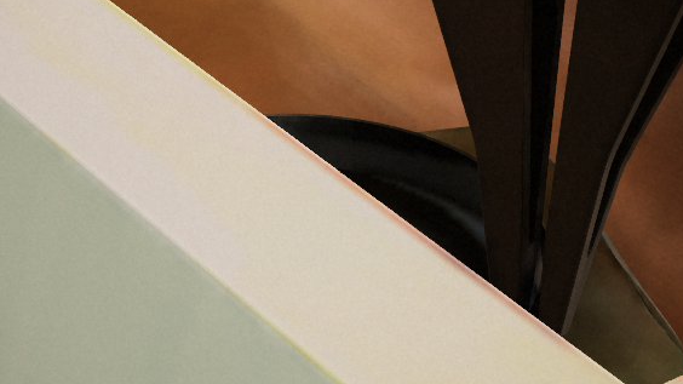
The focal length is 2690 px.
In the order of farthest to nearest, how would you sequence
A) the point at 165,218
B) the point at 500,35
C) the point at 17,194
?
the point at 500,35 → the point at 17,194 → the point at 165,218

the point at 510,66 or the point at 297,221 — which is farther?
the point at 510,66

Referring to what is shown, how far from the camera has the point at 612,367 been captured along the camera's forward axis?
455 mm

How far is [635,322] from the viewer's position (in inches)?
18.43

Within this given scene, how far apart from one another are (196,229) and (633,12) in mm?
178

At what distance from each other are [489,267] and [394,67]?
0.419 ft

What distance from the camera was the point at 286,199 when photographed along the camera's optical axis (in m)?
0.259

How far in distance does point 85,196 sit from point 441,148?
228mm

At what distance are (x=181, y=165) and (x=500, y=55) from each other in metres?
0.168

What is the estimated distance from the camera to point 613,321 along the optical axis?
0.467 m

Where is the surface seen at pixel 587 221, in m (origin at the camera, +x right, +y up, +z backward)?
(0.040, -0.005, -0.434)

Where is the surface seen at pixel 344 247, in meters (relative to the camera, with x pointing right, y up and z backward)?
(0.000, -0.005, -0.252)

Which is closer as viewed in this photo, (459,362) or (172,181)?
(459,362)

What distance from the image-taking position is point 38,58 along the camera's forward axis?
11.16 inches

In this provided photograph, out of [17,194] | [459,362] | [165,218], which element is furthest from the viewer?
[17,194]

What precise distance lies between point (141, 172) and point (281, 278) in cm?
2.4

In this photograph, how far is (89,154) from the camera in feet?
0.874

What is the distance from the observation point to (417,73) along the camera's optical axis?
0.560m

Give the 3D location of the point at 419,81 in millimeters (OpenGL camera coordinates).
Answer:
(16, 23, -557)

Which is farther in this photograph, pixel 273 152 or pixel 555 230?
pixel 555 230

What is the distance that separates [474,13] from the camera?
42.6cm

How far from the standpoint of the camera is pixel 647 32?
1.379 feet
